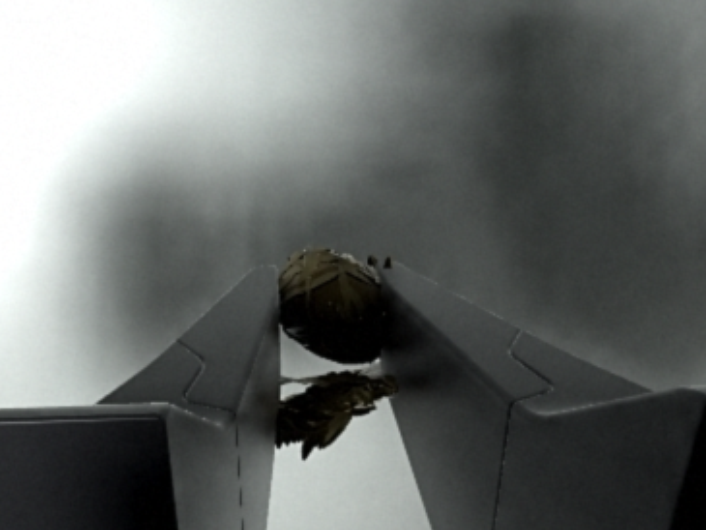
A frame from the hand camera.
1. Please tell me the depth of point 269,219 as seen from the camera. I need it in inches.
6.3 inches
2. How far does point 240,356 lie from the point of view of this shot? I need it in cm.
7.2 centimeters
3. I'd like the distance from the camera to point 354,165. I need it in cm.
16.1 centimeters
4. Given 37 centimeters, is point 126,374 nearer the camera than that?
yes
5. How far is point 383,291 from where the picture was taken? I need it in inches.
4.0 inches
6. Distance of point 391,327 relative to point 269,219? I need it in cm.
7.1 centimeters
